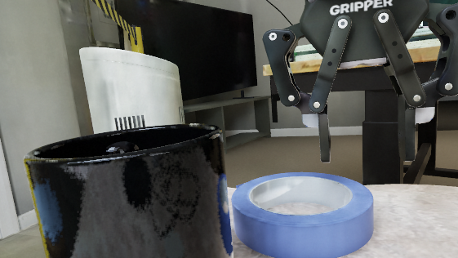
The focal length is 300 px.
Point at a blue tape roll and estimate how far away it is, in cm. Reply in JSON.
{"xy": [291, 243], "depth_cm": 18.9}
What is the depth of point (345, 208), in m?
0.203
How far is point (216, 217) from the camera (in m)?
0.123
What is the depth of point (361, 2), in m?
0.203
